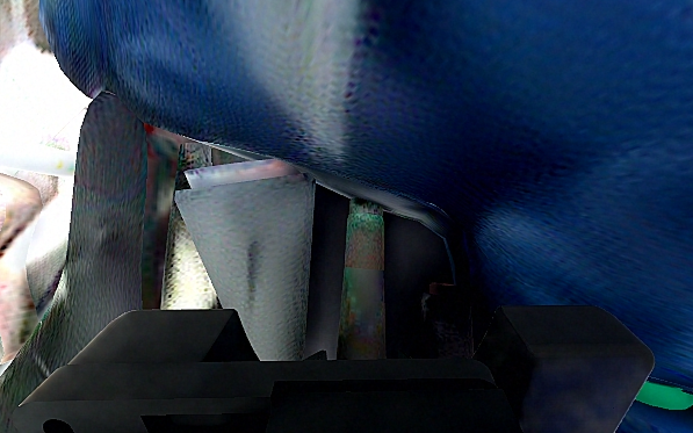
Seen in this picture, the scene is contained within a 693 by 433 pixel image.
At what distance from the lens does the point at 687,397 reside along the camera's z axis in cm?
7.9

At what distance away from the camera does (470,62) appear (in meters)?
0.07

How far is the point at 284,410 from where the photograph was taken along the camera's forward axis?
0.119 ft

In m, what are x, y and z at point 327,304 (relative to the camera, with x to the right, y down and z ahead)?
(-0.009, 0.049, 0.169)

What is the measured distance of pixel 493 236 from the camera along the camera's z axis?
10.4 centimetres

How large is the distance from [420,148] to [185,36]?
0.09 meters

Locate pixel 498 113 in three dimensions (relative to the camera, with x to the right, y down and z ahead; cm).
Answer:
(4.0, -2.7, 7.4)

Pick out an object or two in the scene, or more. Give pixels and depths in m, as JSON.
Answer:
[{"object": "grey thread cone", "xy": [252, 272], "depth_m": 0.130}]

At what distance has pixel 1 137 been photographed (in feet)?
0.53

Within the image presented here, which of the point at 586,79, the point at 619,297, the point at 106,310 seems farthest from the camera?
the point at 106,310

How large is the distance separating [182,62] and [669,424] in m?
0.19

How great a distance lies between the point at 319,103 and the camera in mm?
92

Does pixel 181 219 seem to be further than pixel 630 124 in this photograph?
Yes

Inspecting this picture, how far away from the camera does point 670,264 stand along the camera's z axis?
0.229 ft

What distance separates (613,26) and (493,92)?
0.077 ft

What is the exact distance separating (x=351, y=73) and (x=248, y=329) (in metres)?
0.12

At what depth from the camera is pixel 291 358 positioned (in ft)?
0.49

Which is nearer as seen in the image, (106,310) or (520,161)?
(520,161)
